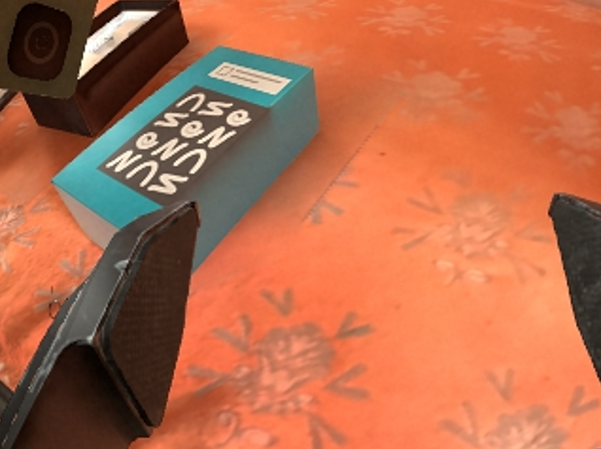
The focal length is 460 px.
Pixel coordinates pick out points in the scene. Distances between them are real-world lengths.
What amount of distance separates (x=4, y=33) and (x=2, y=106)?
0.342 meters

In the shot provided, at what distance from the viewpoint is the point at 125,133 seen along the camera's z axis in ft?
1.015

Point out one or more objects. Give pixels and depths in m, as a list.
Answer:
- open phone box (116, 85): 0.424 m
- teal box (265, 110): 0.306 m

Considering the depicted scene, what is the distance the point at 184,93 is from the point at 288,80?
80 millimetres

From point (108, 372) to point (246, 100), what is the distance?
10.86 inches

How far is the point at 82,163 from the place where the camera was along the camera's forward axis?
0.294 metres

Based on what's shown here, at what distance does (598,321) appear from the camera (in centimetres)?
7.8

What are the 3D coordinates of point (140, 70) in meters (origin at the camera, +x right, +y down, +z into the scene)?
(-0.172, -0.158, 0.451)

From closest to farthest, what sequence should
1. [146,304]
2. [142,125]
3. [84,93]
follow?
1. [146,304]
2. [142,125]
3. [84,93]

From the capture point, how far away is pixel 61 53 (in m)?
0.245

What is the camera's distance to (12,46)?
21.3cm

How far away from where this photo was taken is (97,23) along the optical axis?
18.78 inches

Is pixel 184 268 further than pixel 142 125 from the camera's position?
No

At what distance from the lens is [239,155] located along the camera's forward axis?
29.9 cm

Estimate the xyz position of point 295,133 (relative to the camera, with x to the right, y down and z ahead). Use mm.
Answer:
(-4, -70, 350)

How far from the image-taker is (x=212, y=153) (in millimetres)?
284

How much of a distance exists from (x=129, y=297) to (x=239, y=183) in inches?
9.72

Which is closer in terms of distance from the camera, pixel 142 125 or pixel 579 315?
pixel 579 315
